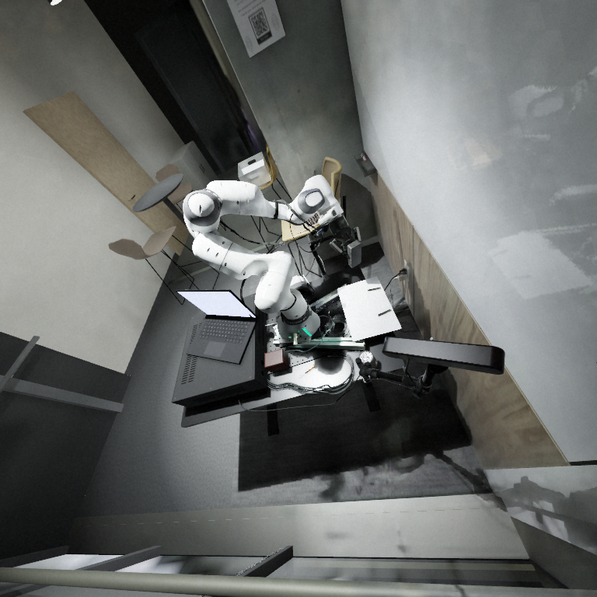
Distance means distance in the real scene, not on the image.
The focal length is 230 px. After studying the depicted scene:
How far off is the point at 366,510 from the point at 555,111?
66.24 inches

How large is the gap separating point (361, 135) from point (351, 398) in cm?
183.1

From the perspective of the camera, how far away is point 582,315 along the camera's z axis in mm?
373

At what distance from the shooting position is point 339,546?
1203 mm

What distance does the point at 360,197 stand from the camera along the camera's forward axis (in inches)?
76.92

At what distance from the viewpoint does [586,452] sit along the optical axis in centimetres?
45.2

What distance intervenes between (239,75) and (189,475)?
8.802 feet

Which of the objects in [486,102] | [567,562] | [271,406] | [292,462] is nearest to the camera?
[486,102]

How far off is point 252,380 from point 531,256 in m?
0.920

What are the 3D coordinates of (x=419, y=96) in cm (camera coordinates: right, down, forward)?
(35.4, -59.3, 67.1)

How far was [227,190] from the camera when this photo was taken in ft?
2.486

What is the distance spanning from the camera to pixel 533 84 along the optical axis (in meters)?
0.338

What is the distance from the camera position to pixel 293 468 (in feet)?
4.870

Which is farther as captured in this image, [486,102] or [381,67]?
[381,67]

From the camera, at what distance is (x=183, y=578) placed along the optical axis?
636mm

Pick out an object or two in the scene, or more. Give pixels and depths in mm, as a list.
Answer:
- laptop [230, 339]: 1102 mm
- white board [373, 301]: 1037 mm
- control box [196, 373]: 1084 mm

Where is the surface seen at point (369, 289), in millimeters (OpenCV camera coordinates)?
(334, -42, 1076)

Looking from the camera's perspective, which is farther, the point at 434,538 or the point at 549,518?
the point at 434,538
